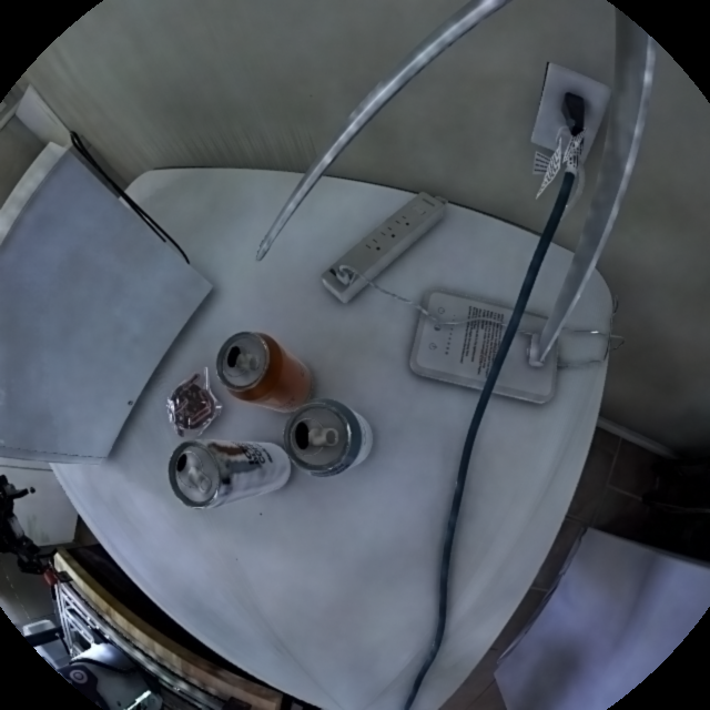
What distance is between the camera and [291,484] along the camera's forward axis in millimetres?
330

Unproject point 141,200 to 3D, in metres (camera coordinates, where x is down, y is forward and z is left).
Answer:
(-0.408, 0.575, 0.563)

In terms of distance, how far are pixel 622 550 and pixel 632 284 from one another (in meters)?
0.80

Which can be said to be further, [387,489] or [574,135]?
[387,489]

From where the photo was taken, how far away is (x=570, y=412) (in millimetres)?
300

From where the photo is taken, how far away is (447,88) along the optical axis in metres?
0.24

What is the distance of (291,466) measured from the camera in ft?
1.10

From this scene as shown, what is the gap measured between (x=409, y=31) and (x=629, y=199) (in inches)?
12.91

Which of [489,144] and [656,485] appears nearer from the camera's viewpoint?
[489,144]

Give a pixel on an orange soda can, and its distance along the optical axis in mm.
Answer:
[243,359], 252 mm

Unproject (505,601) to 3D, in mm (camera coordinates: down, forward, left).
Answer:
(301, 245, -183)

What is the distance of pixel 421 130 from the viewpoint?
313 millimetres

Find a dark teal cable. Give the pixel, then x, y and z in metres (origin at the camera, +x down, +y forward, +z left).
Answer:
(564, 193), at (-0.127, 0.172, -0.165)

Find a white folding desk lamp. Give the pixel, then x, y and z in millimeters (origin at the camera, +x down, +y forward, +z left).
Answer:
[533, 378], at (28, 304, -206)

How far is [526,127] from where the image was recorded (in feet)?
0.78

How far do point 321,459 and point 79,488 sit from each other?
0.57 m

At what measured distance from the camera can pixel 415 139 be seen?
1.085 feet

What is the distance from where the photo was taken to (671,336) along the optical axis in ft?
1.16

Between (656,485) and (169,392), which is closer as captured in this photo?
(169,392)

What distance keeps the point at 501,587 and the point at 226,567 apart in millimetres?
352
